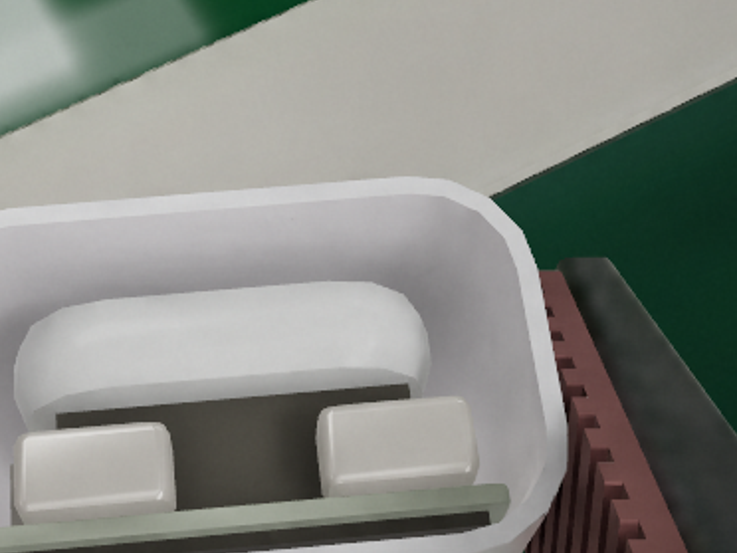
[INFO] the surface at [450, 292] distance to camera: 11.5 cm
[INFO] distance camera to the surface at [563, 437]: 9.7 cm
[INFO] depth to the surface at [60, 70]: 21.5 cm
